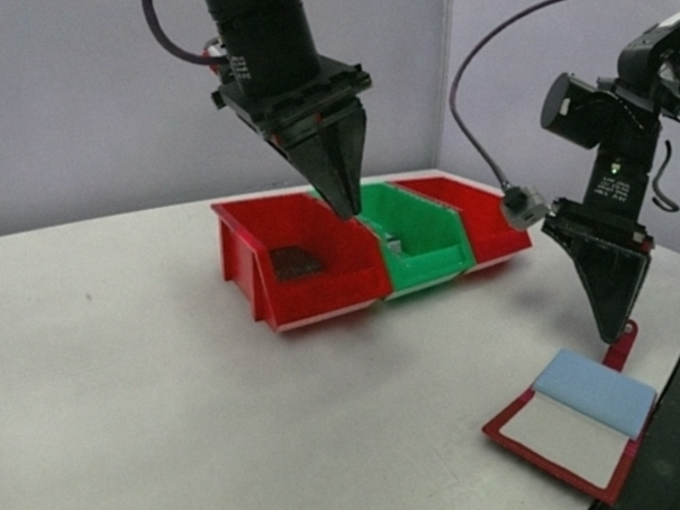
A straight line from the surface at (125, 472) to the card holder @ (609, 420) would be 33.4 cm long.
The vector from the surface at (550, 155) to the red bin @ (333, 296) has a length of 72.6 cm.
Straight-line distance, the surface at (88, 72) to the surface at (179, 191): 27.4 cm.
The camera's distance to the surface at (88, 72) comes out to 55.9 cm.
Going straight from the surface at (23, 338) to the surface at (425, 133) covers 99.0 cm.
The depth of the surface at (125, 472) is 21.9 cm.
